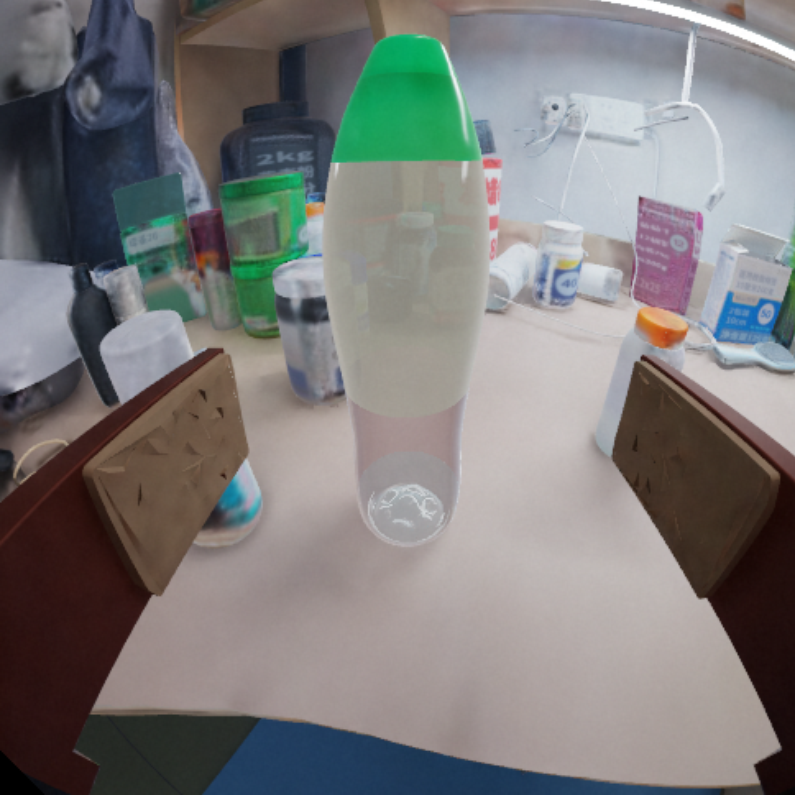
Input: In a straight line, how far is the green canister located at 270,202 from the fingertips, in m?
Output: Estimated at 0.343 m.
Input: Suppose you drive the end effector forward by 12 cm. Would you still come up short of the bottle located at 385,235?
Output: No
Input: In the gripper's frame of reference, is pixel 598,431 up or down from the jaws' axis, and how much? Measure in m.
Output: The gripper's vertical error to pixel 598,431, expressed in its own frame, is 0.106 m down.
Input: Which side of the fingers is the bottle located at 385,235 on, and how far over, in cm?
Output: Something like 1.3 cm to the left.
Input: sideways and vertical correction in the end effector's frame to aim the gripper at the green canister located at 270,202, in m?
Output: Move 0.150 m to the left and 0.060 m up.
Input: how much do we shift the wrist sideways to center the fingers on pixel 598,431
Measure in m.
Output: Maybe 0.127 m to the right.
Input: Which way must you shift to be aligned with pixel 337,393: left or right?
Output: Left.
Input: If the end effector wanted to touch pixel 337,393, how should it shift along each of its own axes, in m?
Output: The TCP reaches pixel 337,393 after a tool-frame translation of 0.071 m to the left, 0.097 m down and 0.212 m forward.
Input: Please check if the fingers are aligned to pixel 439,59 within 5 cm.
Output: No
